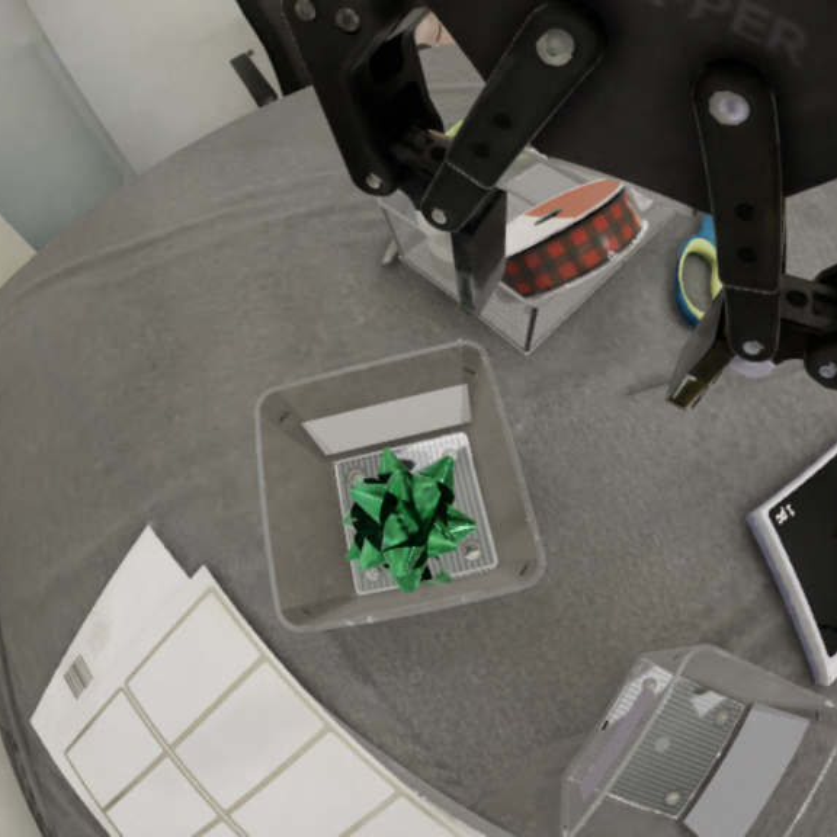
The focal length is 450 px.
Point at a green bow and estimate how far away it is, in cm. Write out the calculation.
Position in the image: (422, 513)
Edge pixels: (394, 581), (424, 468)
Size in pixels = √((424 − 394)² + (581 − 468)²) = 117 px
Real size ≈ 5.4 cm
Depth = focal length × real size / size in pixels = 450 × 5.4 / 117 = 20.8 cm
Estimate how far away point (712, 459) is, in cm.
23.3
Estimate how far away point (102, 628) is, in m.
0.21
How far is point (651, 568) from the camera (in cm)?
21.3
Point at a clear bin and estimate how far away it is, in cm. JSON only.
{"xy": [763, 731], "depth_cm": 15.0}
